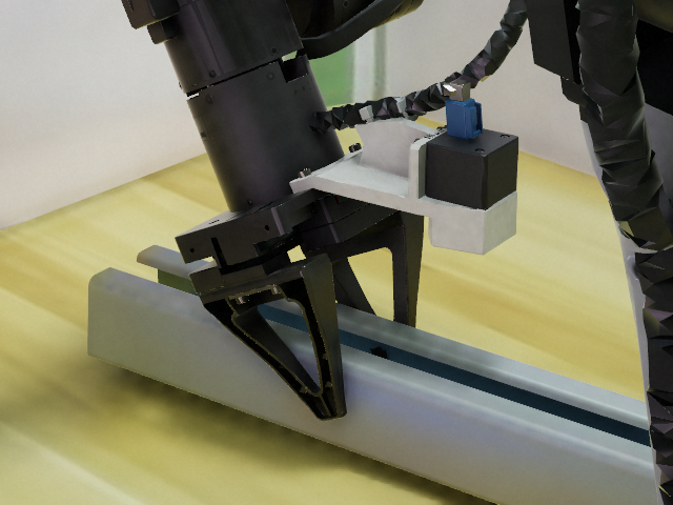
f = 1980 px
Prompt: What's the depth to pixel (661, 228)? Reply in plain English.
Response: 14.1 inches or so.

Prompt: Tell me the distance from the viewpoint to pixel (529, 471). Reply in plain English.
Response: About 32.5 inches from the camera.

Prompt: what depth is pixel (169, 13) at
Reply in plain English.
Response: Roughly 33.4 inches.

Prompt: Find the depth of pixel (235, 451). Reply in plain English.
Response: 35.3 inches from the camera.

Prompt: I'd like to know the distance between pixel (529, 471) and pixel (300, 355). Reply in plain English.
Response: It's about 4.7 inches.

